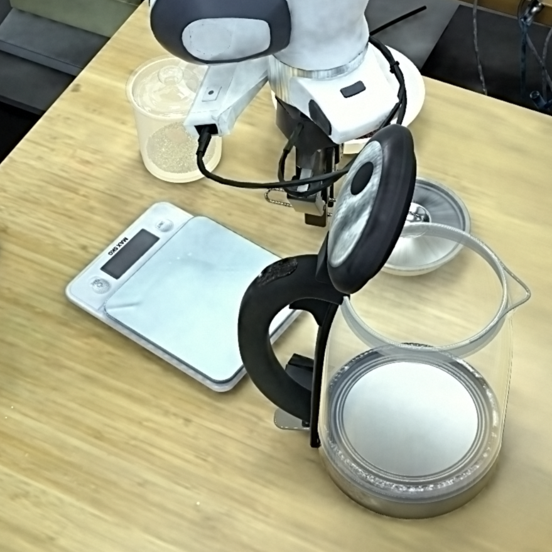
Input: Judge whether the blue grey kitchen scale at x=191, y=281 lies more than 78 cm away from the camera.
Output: yes
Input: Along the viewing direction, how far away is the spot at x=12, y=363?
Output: about 116.6 cm
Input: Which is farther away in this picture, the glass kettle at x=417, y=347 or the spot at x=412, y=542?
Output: the spot at x=412, y=542
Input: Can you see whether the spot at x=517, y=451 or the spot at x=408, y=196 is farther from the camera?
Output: the spot at x=517, y=451
